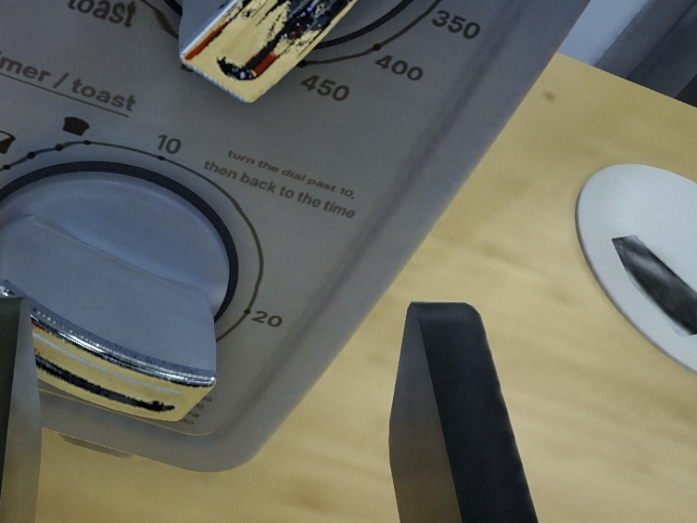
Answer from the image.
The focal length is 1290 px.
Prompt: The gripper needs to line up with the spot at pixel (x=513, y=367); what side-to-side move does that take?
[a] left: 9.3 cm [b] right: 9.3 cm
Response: [b]

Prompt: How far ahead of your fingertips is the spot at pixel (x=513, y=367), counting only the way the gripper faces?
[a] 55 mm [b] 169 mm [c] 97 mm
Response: [b]

